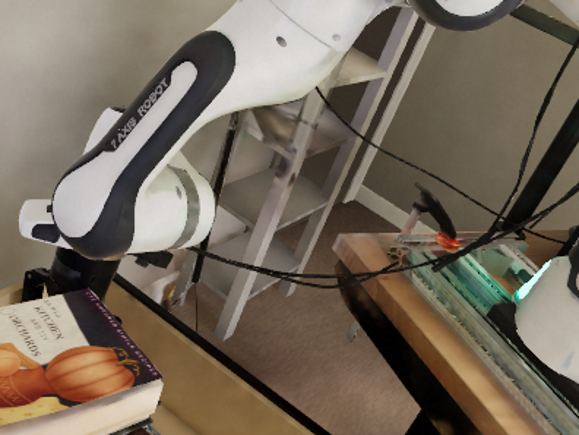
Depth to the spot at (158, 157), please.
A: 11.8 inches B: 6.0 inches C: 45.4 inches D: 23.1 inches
D
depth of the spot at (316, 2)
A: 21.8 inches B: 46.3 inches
A
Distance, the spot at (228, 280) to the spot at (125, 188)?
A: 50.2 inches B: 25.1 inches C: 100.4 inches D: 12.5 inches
A
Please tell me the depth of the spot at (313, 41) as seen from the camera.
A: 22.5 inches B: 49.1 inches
A
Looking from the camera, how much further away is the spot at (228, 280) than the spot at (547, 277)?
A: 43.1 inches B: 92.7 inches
A
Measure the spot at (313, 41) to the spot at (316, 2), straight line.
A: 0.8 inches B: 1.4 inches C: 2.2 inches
B
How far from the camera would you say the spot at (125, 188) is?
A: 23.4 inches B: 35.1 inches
A
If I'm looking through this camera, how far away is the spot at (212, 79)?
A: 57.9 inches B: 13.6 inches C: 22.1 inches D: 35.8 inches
C
